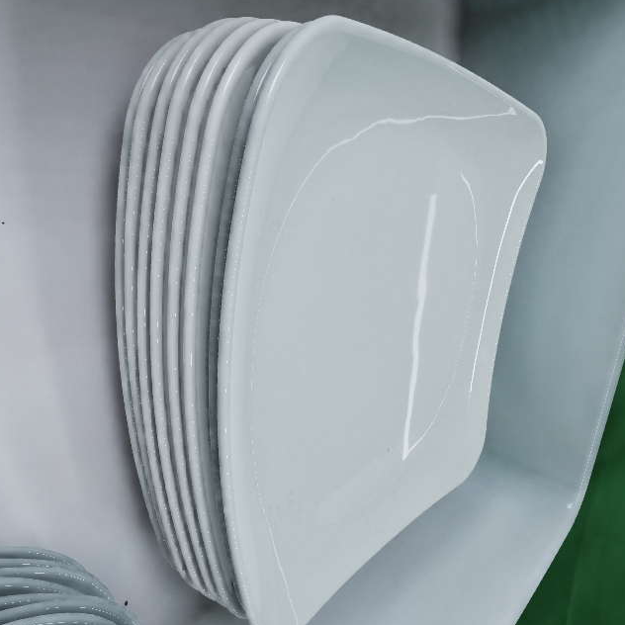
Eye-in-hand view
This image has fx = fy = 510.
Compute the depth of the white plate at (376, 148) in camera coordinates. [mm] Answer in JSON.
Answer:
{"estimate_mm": 214}
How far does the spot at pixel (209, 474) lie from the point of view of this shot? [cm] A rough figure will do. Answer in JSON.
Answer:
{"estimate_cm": 19}
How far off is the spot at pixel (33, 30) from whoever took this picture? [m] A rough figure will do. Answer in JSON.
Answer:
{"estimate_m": 0.18}
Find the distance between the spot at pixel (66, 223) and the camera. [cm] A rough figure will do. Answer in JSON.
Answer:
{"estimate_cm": 19}
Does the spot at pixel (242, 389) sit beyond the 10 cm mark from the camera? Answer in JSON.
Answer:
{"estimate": true}
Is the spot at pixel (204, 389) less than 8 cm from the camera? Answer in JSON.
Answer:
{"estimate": false}
